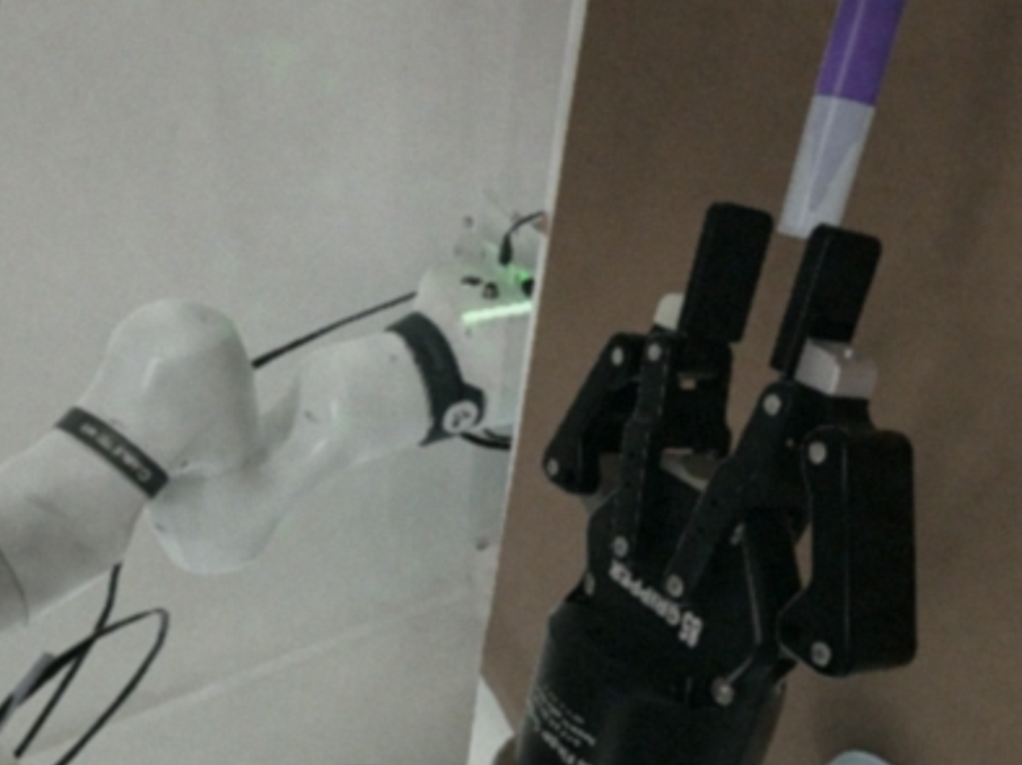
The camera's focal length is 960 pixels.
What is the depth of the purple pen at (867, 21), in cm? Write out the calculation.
True span ≈ 1.5 cm
Edge pixels: (837, 13), (897, 30)
Span in the image = √((897 − 837)² + (30 − 13)²) = 62 px
Distance from the camera = focal length × true span ÷ span in the image = 960 × 1.5 ÷ 62 = 23.2 cm
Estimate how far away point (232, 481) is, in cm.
79.8
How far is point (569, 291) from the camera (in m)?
0.700
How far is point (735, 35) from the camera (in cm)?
49.2
